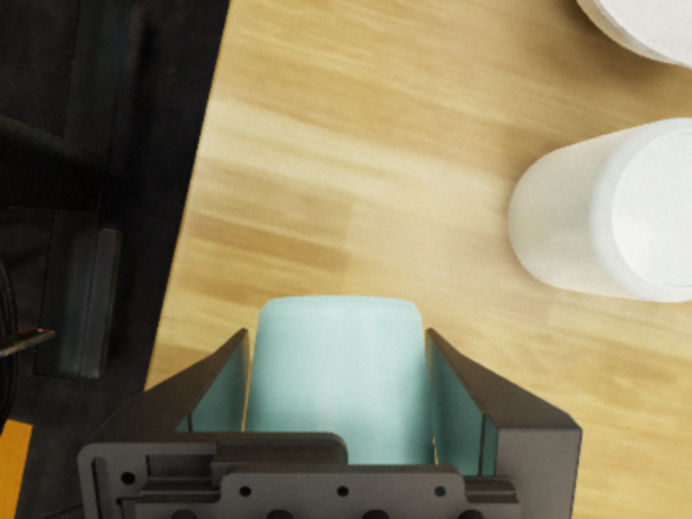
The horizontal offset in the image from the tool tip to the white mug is 4 in right.
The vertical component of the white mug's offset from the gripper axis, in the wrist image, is 2 in up.
